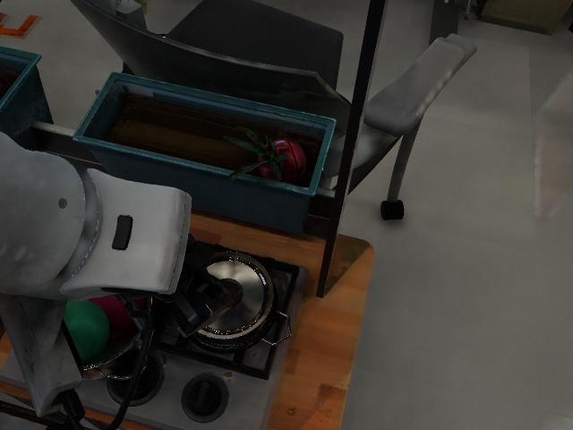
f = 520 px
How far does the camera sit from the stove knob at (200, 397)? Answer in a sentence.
The depth of the stove knob at (200, 397) is 53.2 cm.
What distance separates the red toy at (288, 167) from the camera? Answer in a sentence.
The range from the camera to the red toy at (288, 167) is 53.2 cm.
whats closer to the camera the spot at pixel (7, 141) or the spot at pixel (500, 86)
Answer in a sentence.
In the comparison between the spot at pixel (7, 141) and the spot at pixel (500, 86), the closer to the camera is the spot at pixel (7, 141).
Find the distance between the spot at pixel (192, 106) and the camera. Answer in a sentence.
The spot at pixel (192, 106) appears at a camera distance of 58.9 cm.
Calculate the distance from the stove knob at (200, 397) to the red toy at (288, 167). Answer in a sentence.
The red toy at (288, 167) lies at a distance from the stove knob at (200, 397) of about 25.2 cm.
